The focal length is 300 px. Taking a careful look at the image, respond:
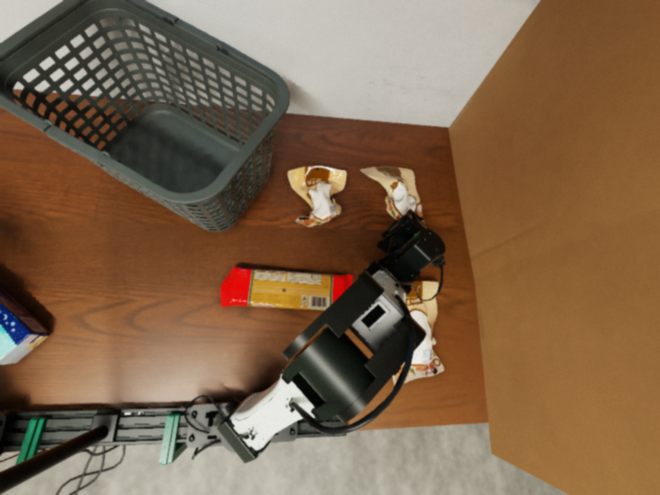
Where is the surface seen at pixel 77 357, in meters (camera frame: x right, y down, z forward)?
(-0.505, 0.221, 0.591)

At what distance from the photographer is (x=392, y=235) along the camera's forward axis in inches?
25.20

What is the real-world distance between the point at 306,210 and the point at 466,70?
0.527 meters

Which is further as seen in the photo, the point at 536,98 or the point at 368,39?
the point at 368,39

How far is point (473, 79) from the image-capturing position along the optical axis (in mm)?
757

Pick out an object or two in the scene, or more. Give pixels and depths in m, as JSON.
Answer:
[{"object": "dark grey plastic basket", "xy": [151, 144], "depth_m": 0.734}]

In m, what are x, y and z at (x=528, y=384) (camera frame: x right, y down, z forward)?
(0.379, 0.261, 0.562)

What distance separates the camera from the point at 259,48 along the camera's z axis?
668 millimetres

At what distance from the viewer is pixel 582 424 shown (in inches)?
17.90

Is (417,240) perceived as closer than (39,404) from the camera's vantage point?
Yes

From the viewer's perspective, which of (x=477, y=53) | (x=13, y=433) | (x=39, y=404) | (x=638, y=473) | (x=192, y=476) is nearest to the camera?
(x=638, y=473)

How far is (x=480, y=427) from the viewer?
4.439ft

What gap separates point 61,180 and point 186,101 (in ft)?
1.151

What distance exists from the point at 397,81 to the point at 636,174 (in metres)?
0.539

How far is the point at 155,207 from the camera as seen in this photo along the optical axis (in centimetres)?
71.1

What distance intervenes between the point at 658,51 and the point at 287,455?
1.513m

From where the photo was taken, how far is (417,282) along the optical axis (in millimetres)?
704

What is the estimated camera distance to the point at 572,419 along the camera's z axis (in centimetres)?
47.0
